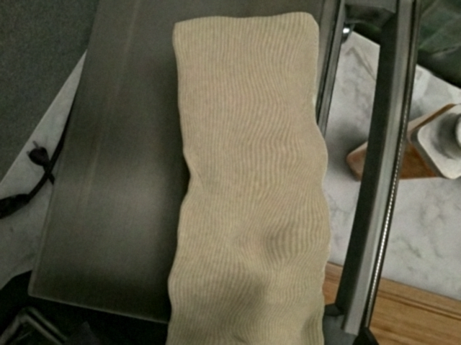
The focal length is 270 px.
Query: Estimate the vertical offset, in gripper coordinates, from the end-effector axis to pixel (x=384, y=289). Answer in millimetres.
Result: 170 millimetres down
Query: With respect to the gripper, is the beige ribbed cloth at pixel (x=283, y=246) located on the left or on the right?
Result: Right
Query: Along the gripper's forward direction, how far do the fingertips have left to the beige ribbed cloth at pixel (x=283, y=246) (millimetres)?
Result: 49 millimetres
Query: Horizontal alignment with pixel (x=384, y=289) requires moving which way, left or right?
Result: Right
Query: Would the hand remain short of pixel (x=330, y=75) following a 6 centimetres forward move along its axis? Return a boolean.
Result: True
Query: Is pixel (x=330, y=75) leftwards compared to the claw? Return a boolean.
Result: False
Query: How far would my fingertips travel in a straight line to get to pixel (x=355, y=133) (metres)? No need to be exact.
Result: 0.39 metres
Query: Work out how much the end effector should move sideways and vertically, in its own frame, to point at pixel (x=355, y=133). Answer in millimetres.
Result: 199 millimetres right / 46 millimetres up
